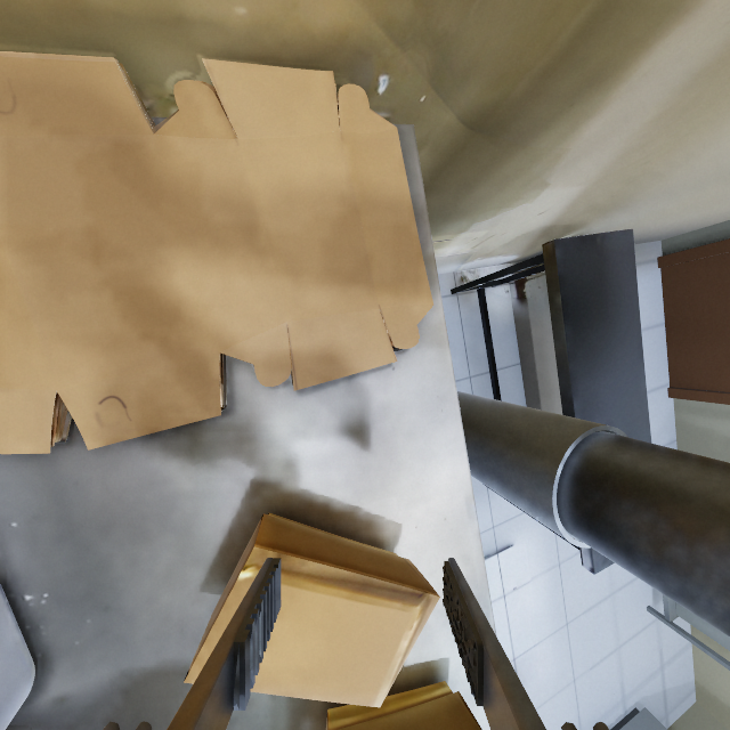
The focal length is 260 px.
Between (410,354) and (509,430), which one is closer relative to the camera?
(410,354)

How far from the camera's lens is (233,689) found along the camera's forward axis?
3.47 inches

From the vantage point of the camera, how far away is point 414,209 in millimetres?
237

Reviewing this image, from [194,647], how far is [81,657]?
7.1cm

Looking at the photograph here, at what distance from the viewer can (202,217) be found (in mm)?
174

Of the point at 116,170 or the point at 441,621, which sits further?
the point at 441,621

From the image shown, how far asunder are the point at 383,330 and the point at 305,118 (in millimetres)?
165

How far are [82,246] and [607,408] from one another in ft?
3.82

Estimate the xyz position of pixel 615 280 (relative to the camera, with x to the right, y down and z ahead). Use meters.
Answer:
(0.773, -0.262, 0.795)

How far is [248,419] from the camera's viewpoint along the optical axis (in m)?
0.21

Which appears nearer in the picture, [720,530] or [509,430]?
[720,530]

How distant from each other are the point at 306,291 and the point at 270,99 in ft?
0.44

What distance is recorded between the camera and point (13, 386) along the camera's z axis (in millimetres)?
151

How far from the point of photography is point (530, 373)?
1.33 m

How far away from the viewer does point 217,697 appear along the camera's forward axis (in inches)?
3.10

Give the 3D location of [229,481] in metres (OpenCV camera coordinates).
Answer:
(-0.107, 0.093, 0.204)

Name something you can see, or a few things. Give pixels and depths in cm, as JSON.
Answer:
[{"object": "flattened brown cardboard boxes", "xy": [177, 264], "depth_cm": 17.1}]

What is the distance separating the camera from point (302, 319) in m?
0.20
